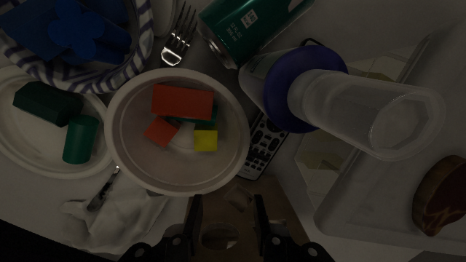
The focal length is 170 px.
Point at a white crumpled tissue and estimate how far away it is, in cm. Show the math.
Pixel: (129, 220)
Edge pixels: (61, 233), (159, 214)
Span in pixels = √((159 - 61)² + (233 - 214)²) = 100 px
Real span ≈ 15.2 cm
Depth = focal length × real span / span in pixels = 170 × 15.2 / 100 = 25.8 cm
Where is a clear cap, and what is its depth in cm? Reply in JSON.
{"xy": [385, 132], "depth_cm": 4.6}
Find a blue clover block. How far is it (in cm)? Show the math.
Pixel: (92, 33)
Edge pixels: (77, 54), (99, 14)
Span in pixels = √((99 - 77)² + (54 - 14)²) = 46 px
Real span ≈ 3.6 cm
Depth = focal length × real span / span in pixels = 170 × 3.6 / 46 = 13.3 cm
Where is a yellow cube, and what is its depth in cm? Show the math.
Pixel: (205, 133)
Edge pixels: (193, 137), (217, 137)
Span in pixels = 217 - 193 = 24 px
Real span ≈ 3.0 cm
Depth = focal length × real span / span in pixels = 170 × 3.0 / 24 = 21.2 cm
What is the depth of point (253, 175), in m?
0.258
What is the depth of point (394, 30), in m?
0.218
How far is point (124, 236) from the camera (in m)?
0.259
